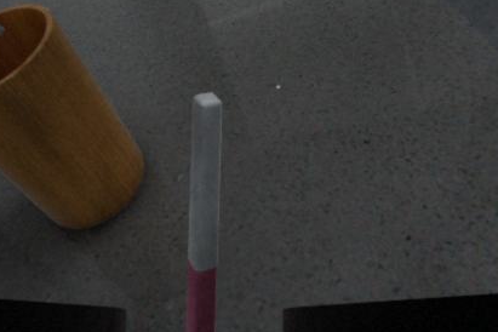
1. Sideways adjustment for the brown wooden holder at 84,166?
left: 7.0 cm
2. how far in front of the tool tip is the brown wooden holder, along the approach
20.4 cm
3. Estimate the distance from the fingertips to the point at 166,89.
31.9 cm
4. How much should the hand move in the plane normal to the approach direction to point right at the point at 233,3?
right: 3.1 cm, then up: 15.7 cm
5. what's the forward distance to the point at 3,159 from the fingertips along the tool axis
18.5 cm
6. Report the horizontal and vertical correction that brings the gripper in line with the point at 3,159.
left: 11.1 cm, then up: 2.3 cm
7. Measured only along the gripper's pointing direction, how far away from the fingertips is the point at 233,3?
35.6 cm
